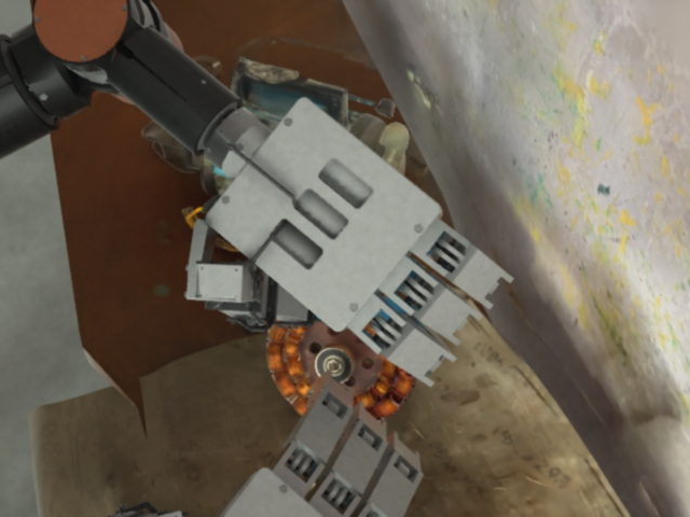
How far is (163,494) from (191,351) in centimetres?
14.3

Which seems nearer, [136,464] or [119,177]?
[136,464]

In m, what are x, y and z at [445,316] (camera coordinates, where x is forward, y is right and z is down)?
(0.625, 0.064, 0.037)

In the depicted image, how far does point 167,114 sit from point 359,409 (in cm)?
25.7

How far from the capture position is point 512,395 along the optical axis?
0.83 metres

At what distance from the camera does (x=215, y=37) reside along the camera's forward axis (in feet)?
3.84

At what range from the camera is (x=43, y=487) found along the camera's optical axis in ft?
3.03

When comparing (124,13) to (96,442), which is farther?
(96,442)

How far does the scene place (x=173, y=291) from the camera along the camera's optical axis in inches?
36.88

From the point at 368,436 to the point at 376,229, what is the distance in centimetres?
16.5

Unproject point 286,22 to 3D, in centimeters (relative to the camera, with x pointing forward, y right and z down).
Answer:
(118.4, -7.1, -28.7)

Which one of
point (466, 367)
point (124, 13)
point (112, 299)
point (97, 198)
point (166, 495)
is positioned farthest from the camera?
point (97, 198)

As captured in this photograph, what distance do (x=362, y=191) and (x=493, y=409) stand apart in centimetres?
30.9

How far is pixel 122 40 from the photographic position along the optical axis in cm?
63.4

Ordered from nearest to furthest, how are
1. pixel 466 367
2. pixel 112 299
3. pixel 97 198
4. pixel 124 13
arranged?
pixel 124 13 → pixel 466 367 → pixel 112 299 → pixel 97 198

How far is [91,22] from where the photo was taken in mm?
635

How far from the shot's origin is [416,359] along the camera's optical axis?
0.63 metres

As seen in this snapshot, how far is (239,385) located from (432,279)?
32.5 centimetres

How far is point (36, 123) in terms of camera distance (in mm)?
683

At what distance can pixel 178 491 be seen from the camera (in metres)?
0.80

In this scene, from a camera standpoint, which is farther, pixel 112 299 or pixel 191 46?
pixel 191 46

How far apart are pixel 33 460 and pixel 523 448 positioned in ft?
1.62

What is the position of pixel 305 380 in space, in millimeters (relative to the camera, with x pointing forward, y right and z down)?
(817, -33, 102)
